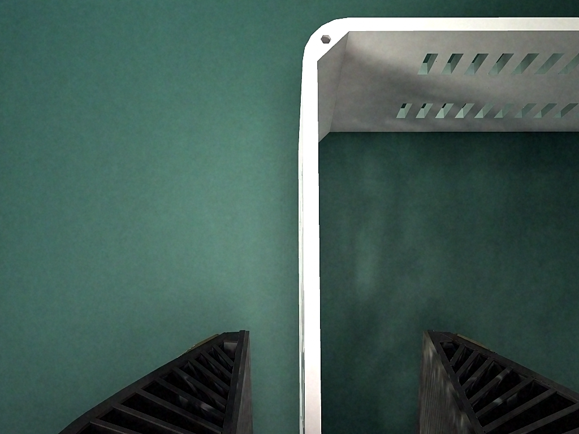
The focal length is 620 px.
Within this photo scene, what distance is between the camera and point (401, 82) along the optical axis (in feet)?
0.445

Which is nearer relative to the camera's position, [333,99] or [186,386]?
[186,386]

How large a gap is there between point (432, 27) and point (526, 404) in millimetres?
67

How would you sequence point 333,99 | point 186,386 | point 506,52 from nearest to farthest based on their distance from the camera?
1. point 186,386
2. point 506,52
3. point 333,99

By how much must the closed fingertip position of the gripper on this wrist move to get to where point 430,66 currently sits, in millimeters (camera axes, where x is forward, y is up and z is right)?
(14, 64, 27)

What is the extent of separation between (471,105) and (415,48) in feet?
0.122

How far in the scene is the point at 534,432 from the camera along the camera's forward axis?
3.22 inches

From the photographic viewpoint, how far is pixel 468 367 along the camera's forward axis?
3.84 inches

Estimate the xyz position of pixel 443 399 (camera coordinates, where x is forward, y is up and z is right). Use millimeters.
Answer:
(95, -28, 24)

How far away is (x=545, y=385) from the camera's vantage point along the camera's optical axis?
0.092 m

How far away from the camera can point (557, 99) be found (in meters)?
0.146

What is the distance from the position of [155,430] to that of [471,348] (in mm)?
53

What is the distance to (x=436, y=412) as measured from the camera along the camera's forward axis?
0.099 meters

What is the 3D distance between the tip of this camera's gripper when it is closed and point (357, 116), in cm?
7.3

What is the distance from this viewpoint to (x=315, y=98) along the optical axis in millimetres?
110

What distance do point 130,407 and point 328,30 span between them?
0.073 meters

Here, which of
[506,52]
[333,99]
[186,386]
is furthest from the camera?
[333,99]

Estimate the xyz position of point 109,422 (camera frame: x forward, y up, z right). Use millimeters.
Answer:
(87, -29, -25)

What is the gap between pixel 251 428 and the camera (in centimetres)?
11.1

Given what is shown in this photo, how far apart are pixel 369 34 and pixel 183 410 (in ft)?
0.240

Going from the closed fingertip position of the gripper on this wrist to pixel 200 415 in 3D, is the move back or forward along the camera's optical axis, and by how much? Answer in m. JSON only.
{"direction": "back", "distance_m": 0.027}

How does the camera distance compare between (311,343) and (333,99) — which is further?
(333,99)

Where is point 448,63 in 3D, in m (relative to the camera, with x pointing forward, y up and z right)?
(0.132, 0.033, 0.034)

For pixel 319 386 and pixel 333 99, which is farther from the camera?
pixel 333 99

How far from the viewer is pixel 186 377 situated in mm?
94

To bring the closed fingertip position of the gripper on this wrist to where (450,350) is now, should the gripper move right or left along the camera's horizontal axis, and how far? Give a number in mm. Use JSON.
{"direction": "right", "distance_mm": 25}
